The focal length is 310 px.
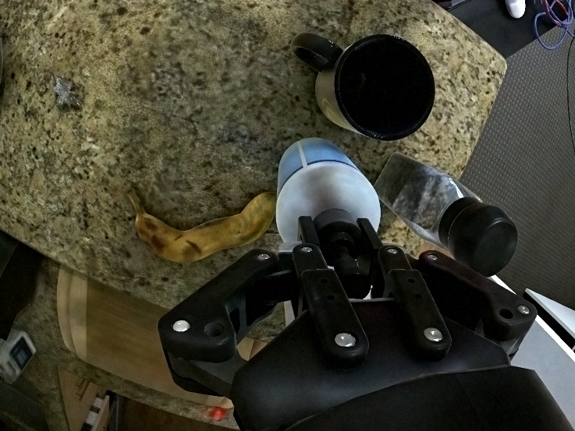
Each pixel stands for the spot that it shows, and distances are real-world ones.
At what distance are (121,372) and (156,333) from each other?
0.18 m

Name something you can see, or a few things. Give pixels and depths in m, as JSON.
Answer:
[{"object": "clear bottle", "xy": [406, 197], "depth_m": 0.259}, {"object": "black mug", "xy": [383, 117], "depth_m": 0.291}]

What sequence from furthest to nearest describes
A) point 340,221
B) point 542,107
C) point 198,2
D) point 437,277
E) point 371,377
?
point 542,107
point 198,2
point 340,221
point 437,277
point 371,377

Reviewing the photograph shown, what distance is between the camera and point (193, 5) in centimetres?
25.4

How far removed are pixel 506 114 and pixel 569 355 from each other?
1205 millimetres

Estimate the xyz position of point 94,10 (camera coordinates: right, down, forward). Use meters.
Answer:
(-0.217, -0.230, 0.241)

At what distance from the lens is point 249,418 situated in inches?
2.33

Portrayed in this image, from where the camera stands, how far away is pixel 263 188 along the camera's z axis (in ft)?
1.09

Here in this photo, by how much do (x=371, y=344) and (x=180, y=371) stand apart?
5.8 cm

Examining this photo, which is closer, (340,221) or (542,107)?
(340,221)

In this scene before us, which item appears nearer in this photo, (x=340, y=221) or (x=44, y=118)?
(x=340, y=221)

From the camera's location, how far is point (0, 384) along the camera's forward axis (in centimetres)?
82.3

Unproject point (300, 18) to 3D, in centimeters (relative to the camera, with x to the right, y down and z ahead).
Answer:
(1.4, -20.1, 26.8)

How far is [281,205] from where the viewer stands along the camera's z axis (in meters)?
0.18

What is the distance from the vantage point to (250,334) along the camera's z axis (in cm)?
40.6

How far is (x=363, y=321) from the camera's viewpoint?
0.292 feet

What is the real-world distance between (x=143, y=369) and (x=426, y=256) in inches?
24.61

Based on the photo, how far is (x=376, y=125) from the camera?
281mm
